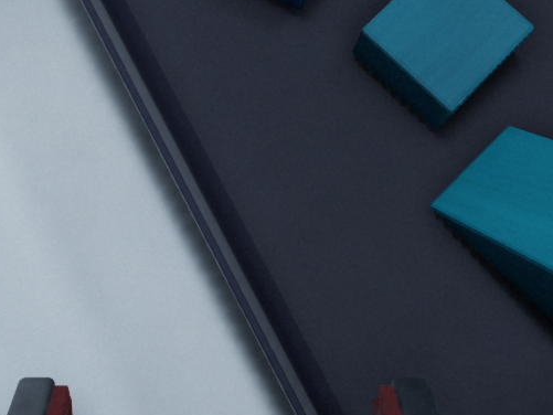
[request] Find the depth of the teal square block @ (427, 21). [cm]
[reply] Approximately 19.8 cm.
[request] Let me know whether the spot at (446, 120) is farther from the camera than 30 cm. (Y/N)
[reply] N.
[request] Give the depth of the spot at (428, 265) relative to the camera. [cm]
[reply] Approximately 20.0 cm.
